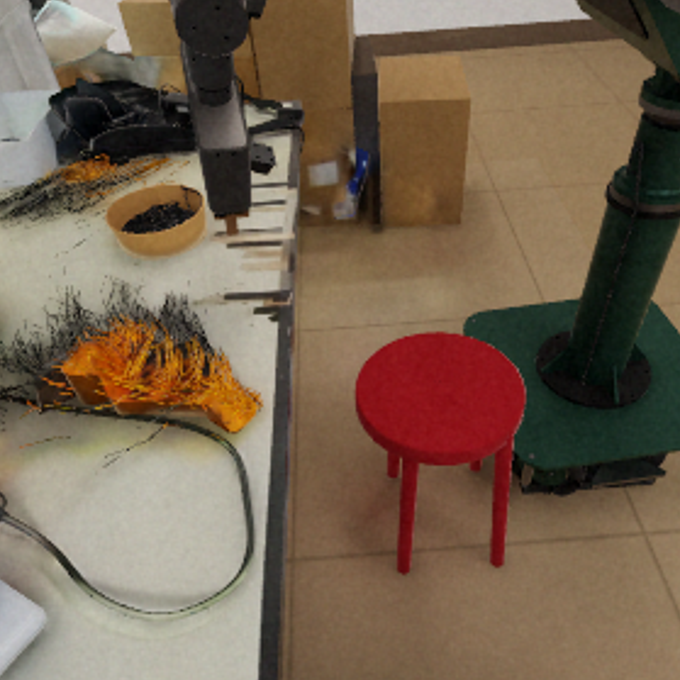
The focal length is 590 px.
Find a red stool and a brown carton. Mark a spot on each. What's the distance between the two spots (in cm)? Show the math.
Red stool: pixel (435, 393), depth ≈ 106.0 cm
Brown carton: pixel (425, 115), depth ≈ 196.9 cm
Difference across the image ≈ 94.5 cm
Depth difference = 196.9 - 106.0 = 90.9 cm
Total distance = sqrt(difference across the image^2 + depth difference^2) = sqrt(94.5^2 + 90.9^2) = 131.1 cm
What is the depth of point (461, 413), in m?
1.025
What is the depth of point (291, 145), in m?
1.099
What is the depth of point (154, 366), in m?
0.683
